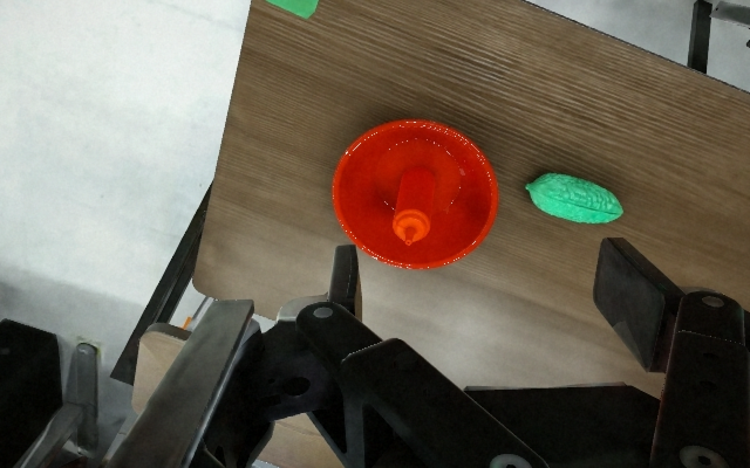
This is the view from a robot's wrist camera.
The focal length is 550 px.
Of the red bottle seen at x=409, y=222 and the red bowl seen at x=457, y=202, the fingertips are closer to the red bottle.
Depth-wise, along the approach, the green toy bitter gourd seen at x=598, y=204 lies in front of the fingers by 0.334 m.
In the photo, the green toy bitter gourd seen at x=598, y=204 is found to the right of the gripper.
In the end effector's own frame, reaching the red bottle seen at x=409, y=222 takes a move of 0.001 m right, 0.106 m down and 0.301 m forward.
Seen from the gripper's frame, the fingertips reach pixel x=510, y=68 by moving 0.095 m right, 0.021 m up and 0.369 m forward.
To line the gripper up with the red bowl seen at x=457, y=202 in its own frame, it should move 0.056 m right and 0.116 m down.
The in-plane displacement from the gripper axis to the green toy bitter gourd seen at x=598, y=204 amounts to 0.181 m right and 0.100 m down.
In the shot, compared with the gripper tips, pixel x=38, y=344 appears lower.
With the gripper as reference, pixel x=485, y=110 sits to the right.
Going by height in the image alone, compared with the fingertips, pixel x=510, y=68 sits higher.
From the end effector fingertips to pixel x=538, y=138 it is 0.397 m.
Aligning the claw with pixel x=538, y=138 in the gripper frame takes 0.129 m right and 0.045 m down.
